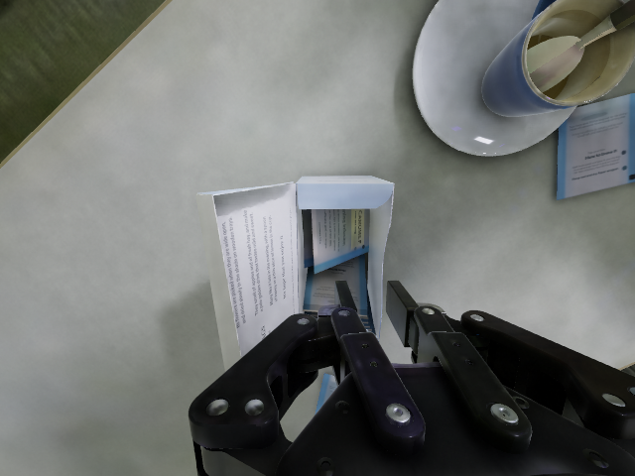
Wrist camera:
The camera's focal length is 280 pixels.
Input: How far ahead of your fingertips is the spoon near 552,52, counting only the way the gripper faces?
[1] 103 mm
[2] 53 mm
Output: [2] 53 mm
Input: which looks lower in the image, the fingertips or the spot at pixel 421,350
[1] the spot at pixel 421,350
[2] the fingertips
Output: [1] the spot at pixel 421,350
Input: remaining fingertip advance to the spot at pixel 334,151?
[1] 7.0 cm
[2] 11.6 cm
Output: [2] 11.6 cm
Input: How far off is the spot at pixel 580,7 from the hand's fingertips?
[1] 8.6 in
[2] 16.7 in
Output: [1] 8.6 in
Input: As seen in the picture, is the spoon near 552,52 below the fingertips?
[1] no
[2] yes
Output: [1] no
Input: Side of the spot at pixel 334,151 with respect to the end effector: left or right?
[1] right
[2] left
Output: [2] left
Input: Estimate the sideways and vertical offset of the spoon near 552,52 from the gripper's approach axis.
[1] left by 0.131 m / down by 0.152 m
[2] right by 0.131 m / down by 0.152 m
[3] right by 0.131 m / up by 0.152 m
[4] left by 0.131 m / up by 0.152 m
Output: [3] right by 0.131 m / up by 0.152 m
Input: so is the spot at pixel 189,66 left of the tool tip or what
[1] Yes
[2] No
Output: [1] Yes
